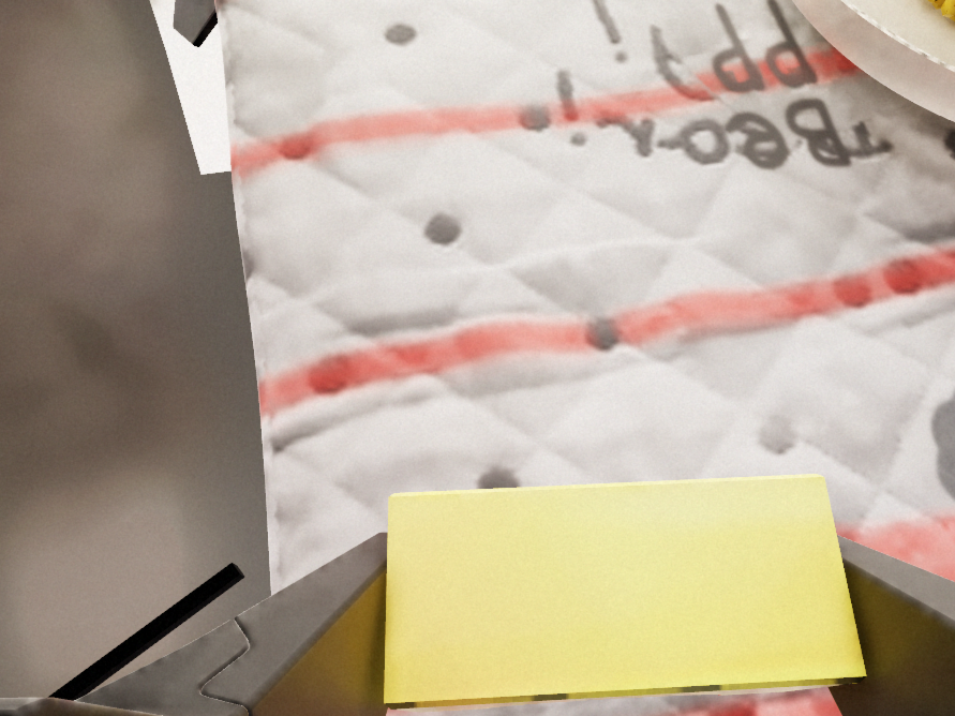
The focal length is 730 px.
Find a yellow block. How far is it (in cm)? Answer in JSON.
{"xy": [770, 615], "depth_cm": 9.2}
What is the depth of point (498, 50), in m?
0.210
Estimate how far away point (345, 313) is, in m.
0.177
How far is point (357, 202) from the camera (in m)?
0.190
